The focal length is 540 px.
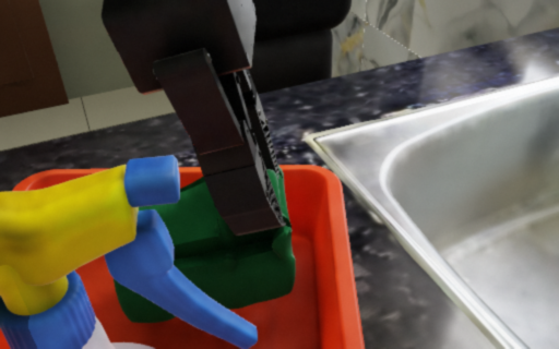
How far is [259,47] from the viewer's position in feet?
2.224

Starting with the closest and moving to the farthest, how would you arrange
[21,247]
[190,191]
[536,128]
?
[21,247] < [190,191] < [536,128]

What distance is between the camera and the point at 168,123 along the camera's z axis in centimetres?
59.0

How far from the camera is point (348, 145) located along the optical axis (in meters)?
0.550

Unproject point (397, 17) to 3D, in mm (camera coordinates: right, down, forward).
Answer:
(326, -432, 1484)

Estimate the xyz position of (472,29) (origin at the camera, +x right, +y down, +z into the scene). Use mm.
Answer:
(438, -329, 1225)

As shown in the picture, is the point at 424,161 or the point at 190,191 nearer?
the point at 190,191

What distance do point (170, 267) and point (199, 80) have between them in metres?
0.084

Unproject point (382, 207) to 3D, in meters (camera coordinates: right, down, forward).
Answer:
(0.090, 0.029, 0.471)

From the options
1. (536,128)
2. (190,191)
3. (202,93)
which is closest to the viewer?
(202,93)

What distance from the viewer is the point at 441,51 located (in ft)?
4.416

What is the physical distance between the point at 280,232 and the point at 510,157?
0.450 m

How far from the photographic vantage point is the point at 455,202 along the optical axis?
64.4cm

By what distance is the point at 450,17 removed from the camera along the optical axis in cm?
128.4

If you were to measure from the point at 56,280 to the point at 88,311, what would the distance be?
0.028 metres

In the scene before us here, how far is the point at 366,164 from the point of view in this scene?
523 mm

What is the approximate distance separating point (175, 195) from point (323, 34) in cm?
57.9

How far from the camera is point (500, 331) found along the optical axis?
14.37 inches

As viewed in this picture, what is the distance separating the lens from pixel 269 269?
0.319 meters

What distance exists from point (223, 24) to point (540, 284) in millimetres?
570

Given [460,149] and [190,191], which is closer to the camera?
[190,191]

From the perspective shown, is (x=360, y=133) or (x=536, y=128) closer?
(x=360, y=133)

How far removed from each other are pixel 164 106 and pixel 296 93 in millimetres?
1673
